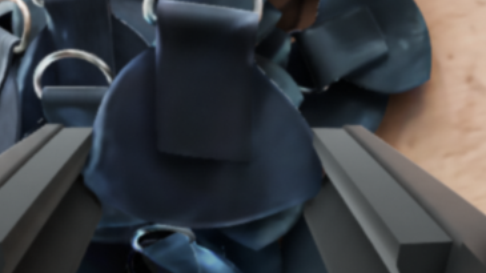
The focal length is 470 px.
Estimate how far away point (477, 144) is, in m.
0.167
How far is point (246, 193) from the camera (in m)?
0.106
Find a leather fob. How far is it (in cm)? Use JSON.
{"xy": [172, 119], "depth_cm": 9.8}
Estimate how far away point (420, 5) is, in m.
0.158
